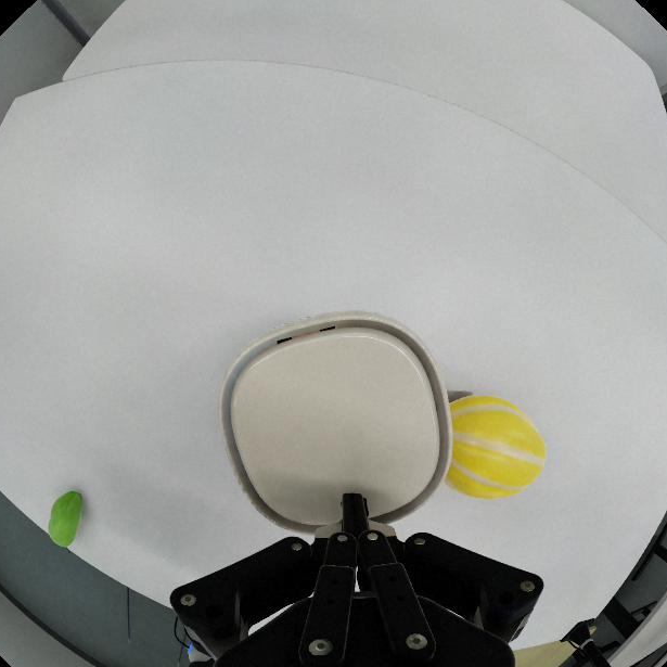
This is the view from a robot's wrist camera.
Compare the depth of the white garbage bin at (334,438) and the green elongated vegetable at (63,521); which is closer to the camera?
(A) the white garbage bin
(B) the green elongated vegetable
A

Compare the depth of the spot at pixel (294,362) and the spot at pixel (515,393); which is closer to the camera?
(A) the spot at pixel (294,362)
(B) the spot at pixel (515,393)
A

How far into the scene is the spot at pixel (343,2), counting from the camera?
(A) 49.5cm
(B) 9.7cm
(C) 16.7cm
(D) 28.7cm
D

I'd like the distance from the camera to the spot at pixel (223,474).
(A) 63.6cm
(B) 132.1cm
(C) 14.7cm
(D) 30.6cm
D

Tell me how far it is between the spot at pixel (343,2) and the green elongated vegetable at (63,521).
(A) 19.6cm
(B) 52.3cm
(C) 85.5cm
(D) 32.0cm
C

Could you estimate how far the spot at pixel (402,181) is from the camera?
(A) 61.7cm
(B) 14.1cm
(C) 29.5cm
C

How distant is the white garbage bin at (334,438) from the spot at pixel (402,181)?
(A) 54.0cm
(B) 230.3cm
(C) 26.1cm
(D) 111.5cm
C

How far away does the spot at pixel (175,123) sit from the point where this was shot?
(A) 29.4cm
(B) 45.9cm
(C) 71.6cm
A

